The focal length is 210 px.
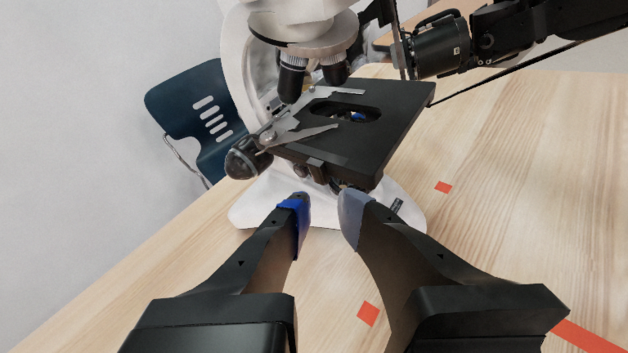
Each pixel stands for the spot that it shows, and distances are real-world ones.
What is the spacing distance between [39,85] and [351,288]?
1.050m

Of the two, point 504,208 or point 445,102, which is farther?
point 445,102

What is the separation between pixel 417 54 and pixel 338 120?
15.6 cm

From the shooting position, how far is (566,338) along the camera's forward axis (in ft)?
0.645

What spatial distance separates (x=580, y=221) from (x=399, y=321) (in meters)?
0.370

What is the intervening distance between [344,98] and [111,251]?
97.8cm

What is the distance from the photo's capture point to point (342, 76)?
0.181 metres

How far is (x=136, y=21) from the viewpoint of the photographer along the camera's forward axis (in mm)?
1042

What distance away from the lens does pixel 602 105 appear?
371 millimetres

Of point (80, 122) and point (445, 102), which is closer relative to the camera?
point (445, 102)

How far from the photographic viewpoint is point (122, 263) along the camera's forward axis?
38.5 centimetres

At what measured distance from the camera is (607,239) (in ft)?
0.786

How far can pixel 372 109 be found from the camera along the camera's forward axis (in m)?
0.214

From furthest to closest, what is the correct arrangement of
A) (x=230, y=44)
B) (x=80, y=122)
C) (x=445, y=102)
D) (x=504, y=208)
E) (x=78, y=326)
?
1. (x=80, y=122)
2. (x=445, y=102)
3. (x=78, y=326)
4. (x=504, y=208)
5. (x=230, y=44)

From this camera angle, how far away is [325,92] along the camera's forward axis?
24.9 cm

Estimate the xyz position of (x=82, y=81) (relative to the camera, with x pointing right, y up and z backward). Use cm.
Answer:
(-83.3, 34.2, -76.1)

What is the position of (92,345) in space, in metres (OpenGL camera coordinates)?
(-0.310, -0.237, -0.297)
